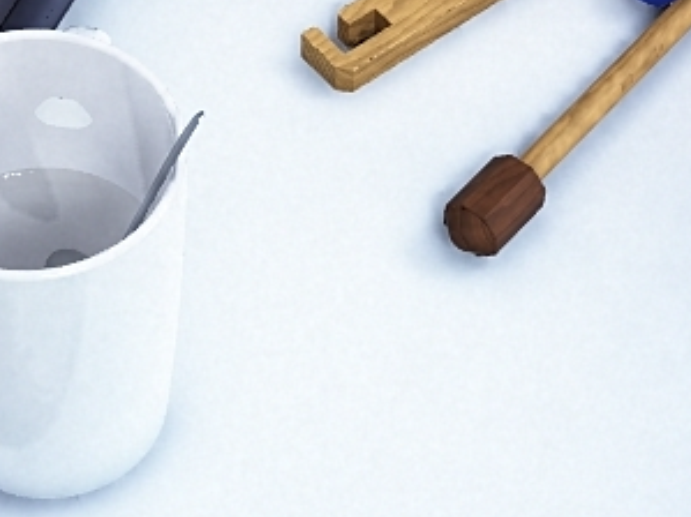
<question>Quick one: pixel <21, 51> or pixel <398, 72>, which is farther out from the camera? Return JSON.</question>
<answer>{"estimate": "pixel <398, 72>"}</answer>
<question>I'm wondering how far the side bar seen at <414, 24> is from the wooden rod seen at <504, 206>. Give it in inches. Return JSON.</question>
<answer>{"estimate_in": 3}</answer>
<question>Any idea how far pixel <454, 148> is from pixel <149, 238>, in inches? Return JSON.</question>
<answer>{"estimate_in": 8}</answer>
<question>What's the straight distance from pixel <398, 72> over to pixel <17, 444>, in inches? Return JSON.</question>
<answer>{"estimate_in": 8}</answer>
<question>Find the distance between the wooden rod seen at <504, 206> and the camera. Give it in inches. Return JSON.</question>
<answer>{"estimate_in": 39}</answer>
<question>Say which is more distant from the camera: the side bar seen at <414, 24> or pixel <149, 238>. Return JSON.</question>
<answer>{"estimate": "side bar seen at <414, 24>"}</answer>
